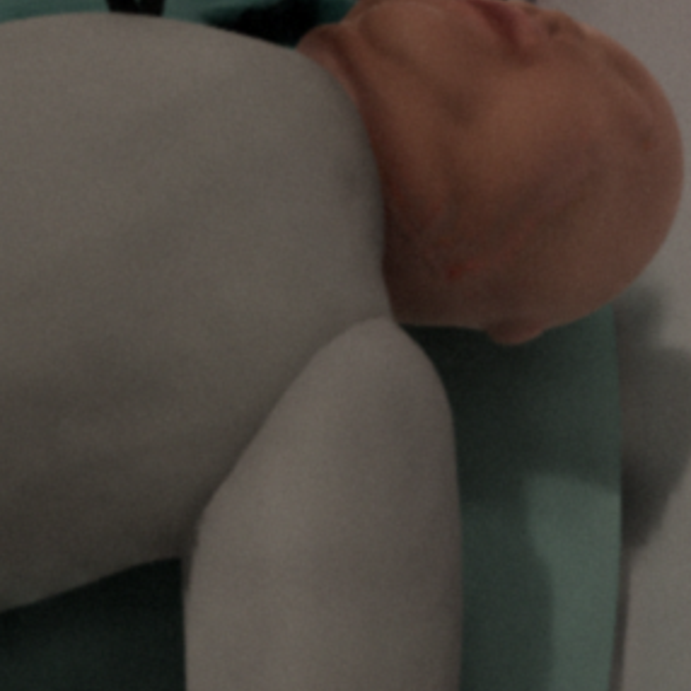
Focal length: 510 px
Question: quick check: the spot at (233, 552) or the spot at (279, 15) closer to cam?
Answer: spot at (233, 552)

Question: Tell me: the spot at (32, 196) or the spot at (617, 250), which is nearer the camera?
Answer: spot at (32, 196)

Question: How far are the spot at (344, 460) and the spot at (402, 138) from each other? Give it in centimetres. Roughly is fine.
Answer: 7

Question: Please tell me the depth of the spot at (402, 138) as seen from the camera. Give it in centimetres. Roughly is fine.
Answer: 10

Question: What distance separates the spot at (344, 460) from the camera? Give it in centimetres. Roughly is fine.
Answer: 6

Question: How far back from the lens is the spot at (445, 469)? Give it in centimetres. Roughly is fine.
Answer: 7

Question: Distance from the spot at (279, 15) to the spot at (445, 469)? Give it in centimetres. Roughly is fine.
Answer: 53

